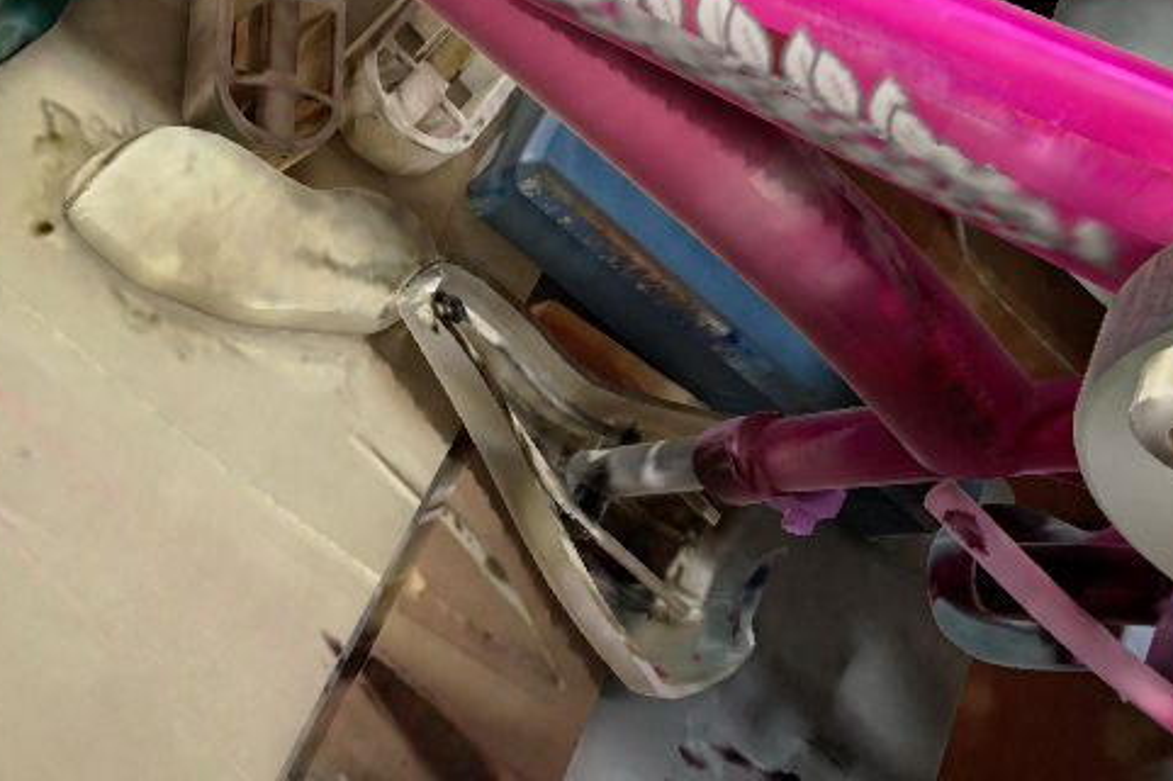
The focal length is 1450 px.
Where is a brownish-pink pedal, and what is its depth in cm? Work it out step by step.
Position in the image: (281, 54)
Edges: (187, 44), (342, 56)
Apparent size = sqrt((342 - 187)^2 + (56 - 44)^2) = 155 px
True size: about 6.6 cm
Distance from the camera = focal length * true size / apparent size = 1450 * 6.6 / 155 = 61.7 cm
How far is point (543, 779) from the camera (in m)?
0.617
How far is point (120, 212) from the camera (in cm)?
55.7
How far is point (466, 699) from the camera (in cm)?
60.7
